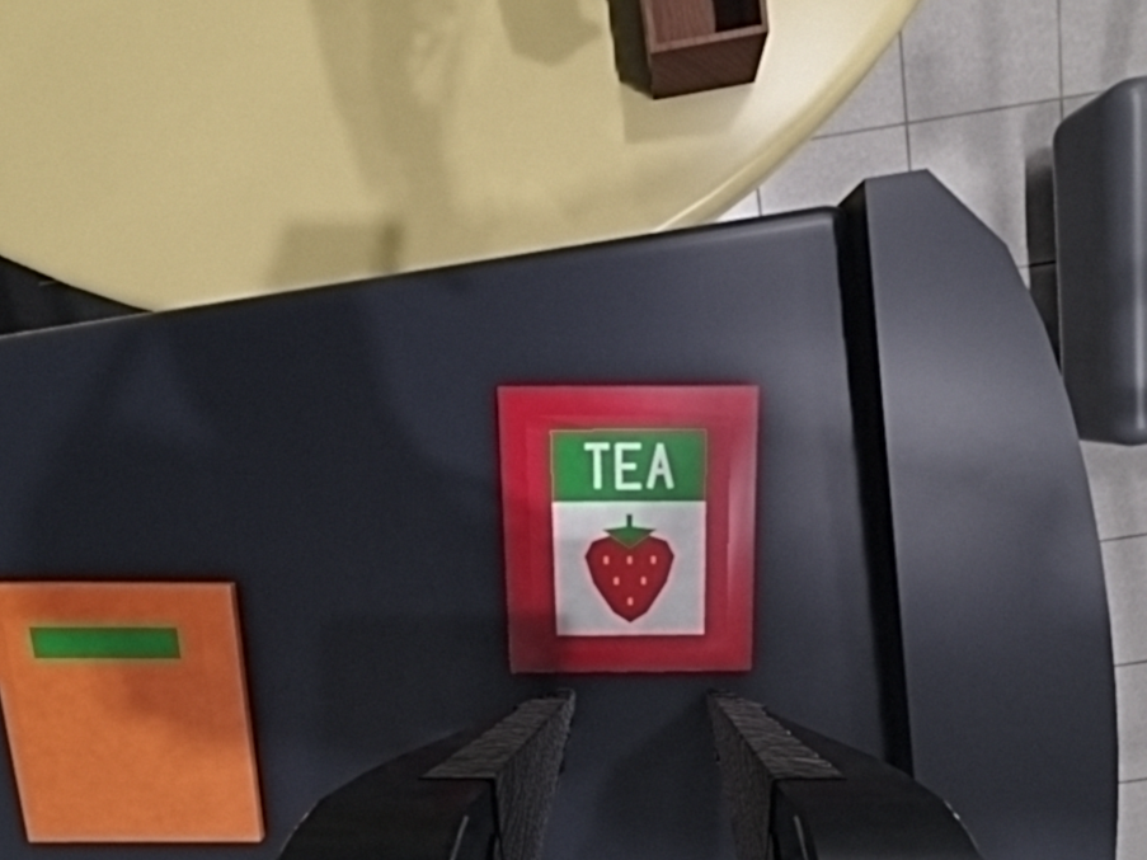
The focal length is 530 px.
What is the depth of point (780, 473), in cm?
13.9
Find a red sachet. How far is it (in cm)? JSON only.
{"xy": [595, 562], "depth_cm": 13.6}
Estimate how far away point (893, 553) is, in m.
0.133
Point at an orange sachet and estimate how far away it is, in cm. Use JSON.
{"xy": [74, 659], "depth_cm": 13.8}
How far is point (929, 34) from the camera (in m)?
1.011
